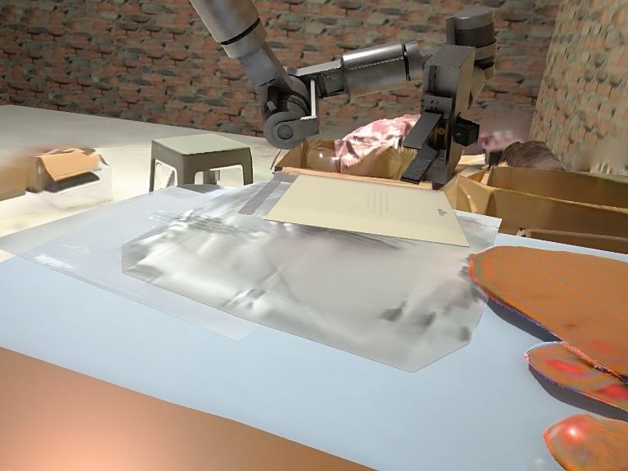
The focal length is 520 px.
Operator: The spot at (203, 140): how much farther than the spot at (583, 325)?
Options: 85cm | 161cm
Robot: 161cm
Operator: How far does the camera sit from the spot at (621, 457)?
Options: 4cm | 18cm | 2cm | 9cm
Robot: 18cm
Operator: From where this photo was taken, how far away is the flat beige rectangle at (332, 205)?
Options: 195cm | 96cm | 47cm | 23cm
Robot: 47cm
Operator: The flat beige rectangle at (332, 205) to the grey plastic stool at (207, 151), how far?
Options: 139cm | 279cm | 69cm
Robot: 139cm
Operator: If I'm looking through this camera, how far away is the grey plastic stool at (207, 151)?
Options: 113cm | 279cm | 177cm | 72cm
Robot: 177cm
